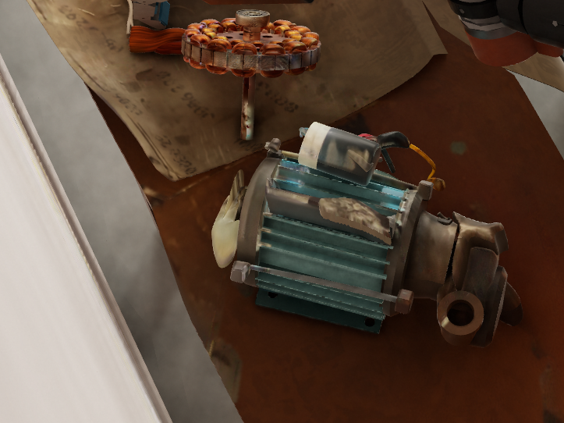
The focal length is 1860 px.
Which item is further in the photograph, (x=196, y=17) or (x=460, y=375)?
(x=196, y=17)

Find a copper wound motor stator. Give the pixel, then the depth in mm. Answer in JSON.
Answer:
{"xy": [250, 33], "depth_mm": 1743}

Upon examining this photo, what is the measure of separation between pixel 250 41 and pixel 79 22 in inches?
7.53

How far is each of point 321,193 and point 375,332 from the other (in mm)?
165

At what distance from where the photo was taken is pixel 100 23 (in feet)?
6.02

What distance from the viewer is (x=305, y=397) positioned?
1702mm

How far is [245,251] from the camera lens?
1626 millimetres

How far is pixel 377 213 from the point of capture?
1571mm

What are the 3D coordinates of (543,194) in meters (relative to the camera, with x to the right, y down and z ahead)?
(0.245, -0.016, 1.749)

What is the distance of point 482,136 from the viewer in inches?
69.81

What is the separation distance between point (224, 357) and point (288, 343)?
0.06m

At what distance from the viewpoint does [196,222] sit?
176.7 cm

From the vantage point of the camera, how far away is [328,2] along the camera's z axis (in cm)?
182.8

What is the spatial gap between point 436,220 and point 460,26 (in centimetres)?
27.5

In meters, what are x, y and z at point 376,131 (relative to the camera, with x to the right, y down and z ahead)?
(0.090, -0.077, 1.784)

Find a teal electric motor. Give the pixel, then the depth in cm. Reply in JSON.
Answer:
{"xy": [390, 245], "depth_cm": 159.8}

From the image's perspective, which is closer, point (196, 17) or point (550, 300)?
point (550, 300)

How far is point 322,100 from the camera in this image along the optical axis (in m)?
1.80
